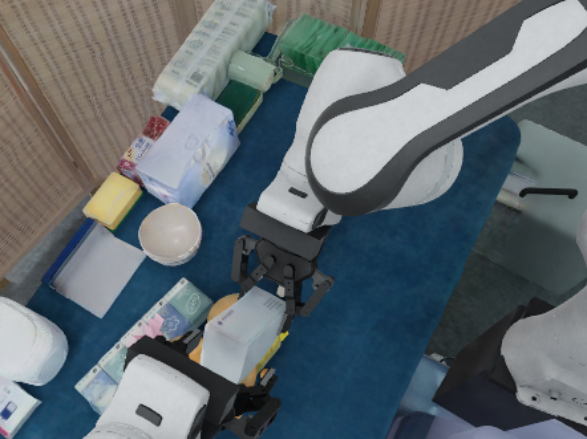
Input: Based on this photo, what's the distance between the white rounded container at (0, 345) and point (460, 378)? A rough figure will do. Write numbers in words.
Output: Eighty-six centimetres
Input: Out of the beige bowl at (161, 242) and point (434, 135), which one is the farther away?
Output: The beige bowl at (161, 242)
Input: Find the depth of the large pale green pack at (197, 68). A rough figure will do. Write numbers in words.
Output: One hundred nine centimetres
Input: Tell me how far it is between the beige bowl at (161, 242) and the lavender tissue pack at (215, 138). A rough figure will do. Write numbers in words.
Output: Twenty-three centimetres
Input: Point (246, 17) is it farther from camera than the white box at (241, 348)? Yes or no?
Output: Yes
